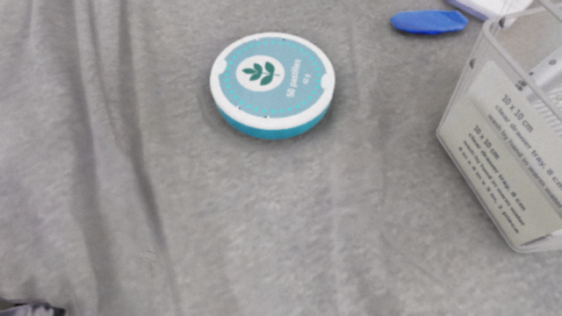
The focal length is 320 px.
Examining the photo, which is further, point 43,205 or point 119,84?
point 119,84

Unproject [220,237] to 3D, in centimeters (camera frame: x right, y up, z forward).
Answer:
(-3.2, -4.2, 17.0)

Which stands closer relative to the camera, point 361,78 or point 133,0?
point 361,78

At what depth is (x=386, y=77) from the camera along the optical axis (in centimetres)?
22.5

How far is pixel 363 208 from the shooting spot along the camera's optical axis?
0.18 m

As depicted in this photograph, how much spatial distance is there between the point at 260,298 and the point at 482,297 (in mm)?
109

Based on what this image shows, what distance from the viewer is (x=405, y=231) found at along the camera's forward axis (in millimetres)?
173

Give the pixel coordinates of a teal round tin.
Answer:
(266,94)

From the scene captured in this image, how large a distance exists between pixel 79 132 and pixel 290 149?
12.2 centimetres

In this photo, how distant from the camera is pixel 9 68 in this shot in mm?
216

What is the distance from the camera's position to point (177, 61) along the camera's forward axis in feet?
0.75

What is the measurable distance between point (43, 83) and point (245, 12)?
0.493ft

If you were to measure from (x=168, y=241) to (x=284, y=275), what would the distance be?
6.3 cm

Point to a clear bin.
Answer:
[509, 178]

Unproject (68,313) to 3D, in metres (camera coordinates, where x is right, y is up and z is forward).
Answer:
(-0.090, -0.067, 0.138)

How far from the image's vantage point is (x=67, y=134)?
7.21 inches

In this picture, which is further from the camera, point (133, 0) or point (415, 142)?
point (133, 0)

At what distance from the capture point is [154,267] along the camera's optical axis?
161mm

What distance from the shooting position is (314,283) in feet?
0.52
